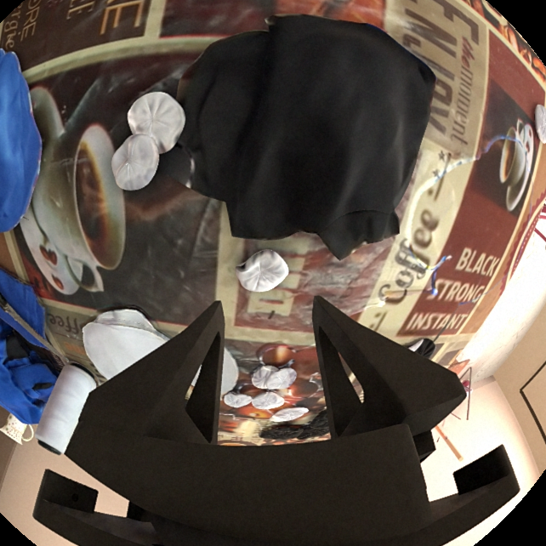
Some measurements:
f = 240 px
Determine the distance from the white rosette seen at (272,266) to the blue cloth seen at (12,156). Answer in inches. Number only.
7.7

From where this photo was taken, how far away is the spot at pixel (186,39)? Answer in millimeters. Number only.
73

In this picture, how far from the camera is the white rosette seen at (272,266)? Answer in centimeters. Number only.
13.6

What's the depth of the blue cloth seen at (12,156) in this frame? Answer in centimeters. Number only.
7.9

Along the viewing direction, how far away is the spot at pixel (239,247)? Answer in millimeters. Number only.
138

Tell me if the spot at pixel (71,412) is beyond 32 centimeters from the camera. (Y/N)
N

